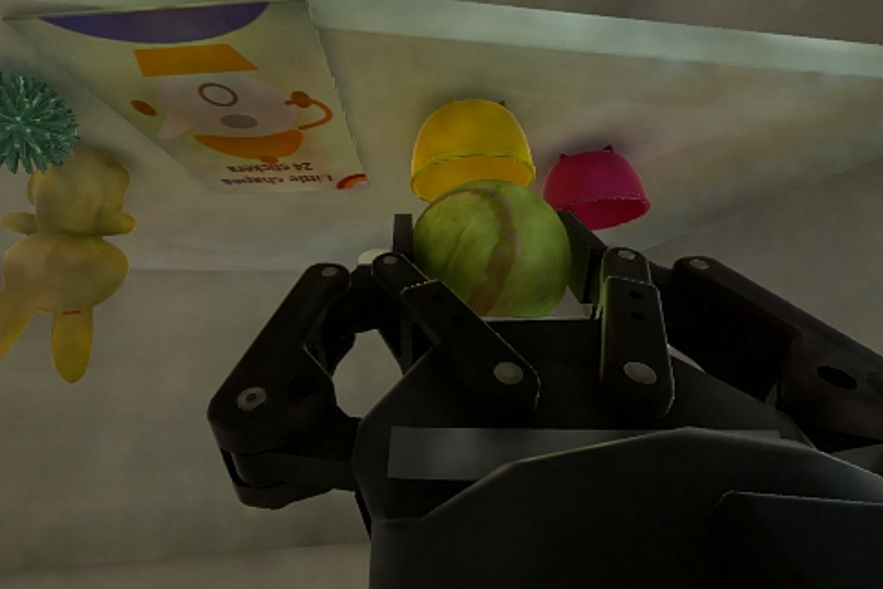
Can you tell me the distance from the gripper's fingers to the sticker book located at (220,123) (centimeters)? Just the number. 13.4
Can you tell me the distance from the gripper's fingers to the yellow toy rabbit (centimeters)? Just the number. 19.9
Can you tell me the distance from the gripper's fingers to the green spiky ball located at (19,112) (centimeters)? Just the number. 19.1
Can you tell me the distance from the gripper's fingers to the pink cup located at (578,178) (centimeters)? Just the number. 8.1
